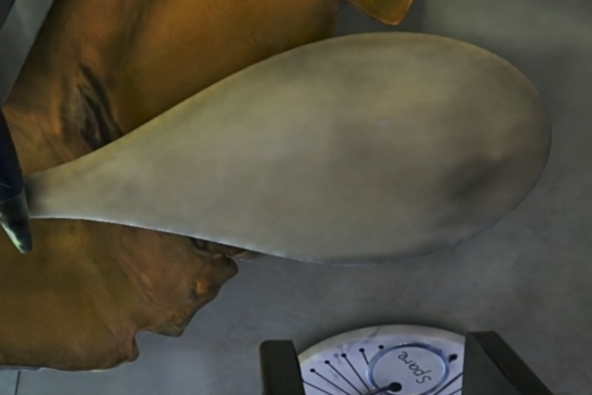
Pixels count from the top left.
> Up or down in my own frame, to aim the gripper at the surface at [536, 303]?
Down.
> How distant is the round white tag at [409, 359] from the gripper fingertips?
4.7 inches.
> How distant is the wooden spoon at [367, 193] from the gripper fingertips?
1.8 inches.
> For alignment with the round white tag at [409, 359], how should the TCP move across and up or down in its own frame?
Right: 1.3 inches and down: 1.7 inches.
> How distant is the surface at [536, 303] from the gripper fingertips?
5.1 inches.
